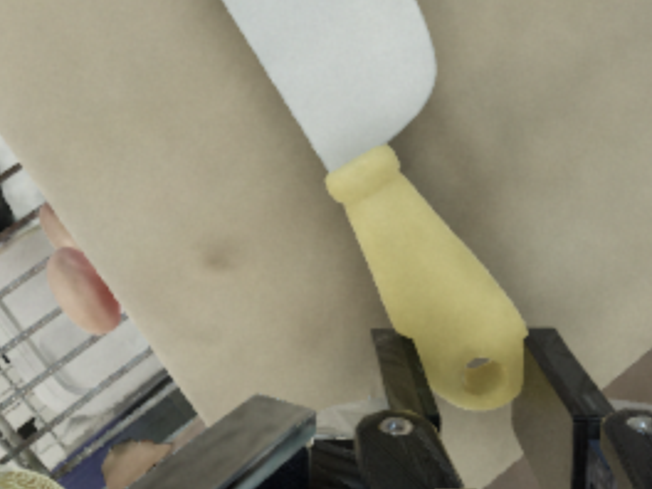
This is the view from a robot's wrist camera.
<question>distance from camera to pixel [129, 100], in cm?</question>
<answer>About 15.1 cm.</answer>
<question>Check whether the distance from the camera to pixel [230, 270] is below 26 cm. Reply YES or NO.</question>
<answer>YES</answer>
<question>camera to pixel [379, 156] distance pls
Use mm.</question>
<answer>Roughly 148 mm from the viewpoint.</answer>
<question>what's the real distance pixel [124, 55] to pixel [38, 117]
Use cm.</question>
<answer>Estimated: 1.9 cm.</answer>
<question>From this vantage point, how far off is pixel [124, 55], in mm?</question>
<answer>The depth is 149 mm.</answer>
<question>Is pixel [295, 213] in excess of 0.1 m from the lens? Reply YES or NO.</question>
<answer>YES</answer>
